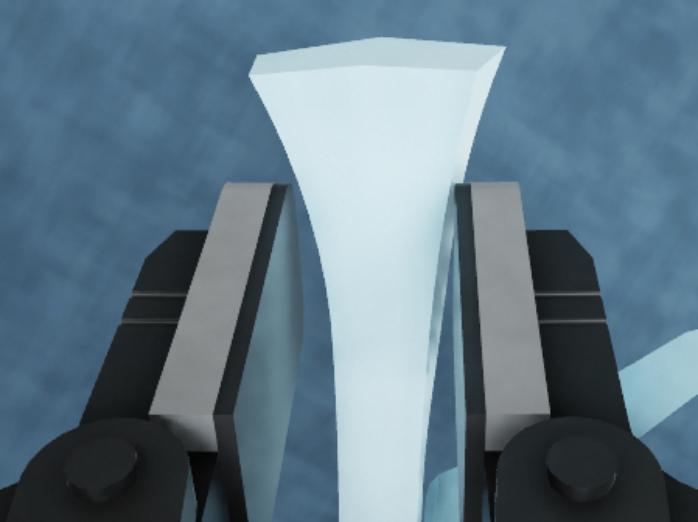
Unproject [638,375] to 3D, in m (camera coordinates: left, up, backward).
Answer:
(-0.036, -0.014, -0.134)

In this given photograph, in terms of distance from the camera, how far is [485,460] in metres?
0.086

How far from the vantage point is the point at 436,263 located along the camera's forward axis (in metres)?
0.115

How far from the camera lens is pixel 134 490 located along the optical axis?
0.260ft

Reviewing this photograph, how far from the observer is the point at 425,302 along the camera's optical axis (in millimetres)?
117

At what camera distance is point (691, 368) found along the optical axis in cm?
12.5

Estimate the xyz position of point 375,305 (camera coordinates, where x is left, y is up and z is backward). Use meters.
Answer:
(-0.003, -0.005, -0.118)

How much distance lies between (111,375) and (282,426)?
0.021 m

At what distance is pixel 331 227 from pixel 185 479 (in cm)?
4.1

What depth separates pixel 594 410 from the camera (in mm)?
90

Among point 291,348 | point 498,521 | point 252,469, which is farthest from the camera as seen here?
point 291,348

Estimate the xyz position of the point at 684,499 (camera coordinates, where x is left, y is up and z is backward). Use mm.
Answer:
(-26, -18, -82)

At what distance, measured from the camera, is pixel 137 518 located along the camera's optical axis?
77 millimetres

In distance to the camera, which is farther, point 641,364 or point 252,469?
point 641,364

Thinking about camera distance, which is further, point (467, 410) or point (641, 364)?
point (641, 364)

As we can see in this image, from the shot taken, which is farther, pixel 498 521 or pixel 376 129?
pixel 376 129

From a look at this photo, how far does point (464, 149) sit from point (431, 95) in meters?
0.011

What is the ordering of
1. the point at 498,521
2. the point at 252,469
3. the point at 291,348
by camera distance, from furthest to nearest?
1. the point at 291,348
2. the point at 252,469
3. the point at 498,521

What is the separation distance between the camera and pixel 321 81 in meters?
0.110

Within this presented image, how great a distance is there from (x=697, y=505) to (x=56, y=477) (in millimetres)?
47

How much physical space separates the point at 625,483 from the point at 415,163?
45 mm

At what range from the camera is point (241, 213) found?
0.109 meters
